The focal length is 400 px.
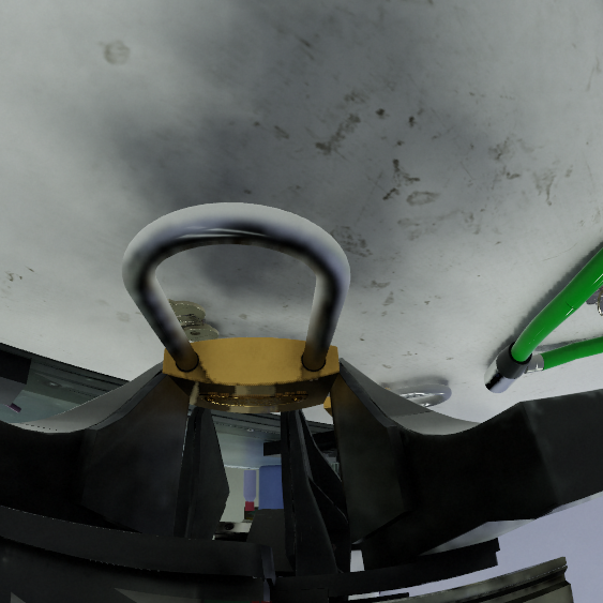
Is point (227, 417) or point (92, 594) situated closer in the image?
point (92, 594)

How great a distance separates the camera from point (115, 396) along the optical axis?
0.317 ft

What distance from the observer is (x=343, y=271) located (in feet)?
0.246

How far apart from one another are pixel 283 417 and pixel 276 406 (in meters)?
0.044

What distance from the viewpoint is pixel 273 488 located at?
2.859 feet

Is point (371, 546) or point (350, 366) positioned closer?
point (371, 546)

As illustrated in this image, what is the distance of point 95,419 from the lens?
7.9cm

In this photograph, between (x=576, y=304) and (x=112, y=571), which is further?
(x=576, y=304)

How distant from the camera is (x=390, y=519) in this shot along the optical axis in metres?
0.076

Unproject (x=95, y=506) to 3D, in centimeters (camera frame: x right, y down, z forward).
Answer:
(-4.0, 4.1, 6.4)

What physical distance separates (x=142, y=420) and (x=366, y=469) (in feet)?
0.196

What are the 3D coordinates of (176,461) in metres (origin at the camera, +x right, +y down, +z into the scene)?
(-0.042, 0.054, 0.123)

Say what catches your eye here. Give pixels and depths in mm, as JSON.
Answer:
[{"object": "green cable lock", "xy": [502, 372], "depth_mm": 245}, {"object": "brass padlock", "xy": [244, 370], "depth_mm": 124}]

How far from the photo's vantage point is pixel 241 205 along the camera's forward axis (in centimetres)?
6.3

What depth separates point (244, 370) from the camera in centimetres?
12.4

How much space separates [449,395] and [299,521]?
188 mm

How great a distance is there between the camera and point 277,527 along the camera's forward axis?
0.212 meters

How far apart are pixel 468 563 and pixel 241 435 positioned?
0.480 metres
